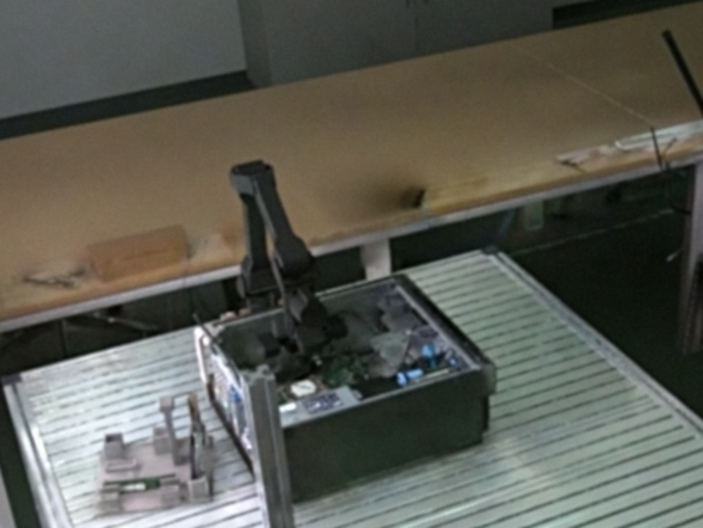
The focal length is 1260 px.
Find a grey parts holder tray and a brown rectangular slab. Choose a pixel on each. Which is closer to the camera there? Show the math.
Grey parts holder tray: at (142, 465), depth ~ 240.8 cm
Brown rectangular slab: at (139, 247), depth ~ 339.5 cm
Comparison: 240.8 < 339.5
Closer: grey parts holder tray
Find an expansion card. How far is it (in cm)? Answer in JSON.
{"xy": [195, 451], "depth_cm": 231.0}
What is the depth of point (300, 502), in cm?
228.9
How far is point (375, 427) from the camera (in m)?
2.28
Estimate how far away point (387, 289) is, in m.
2.65
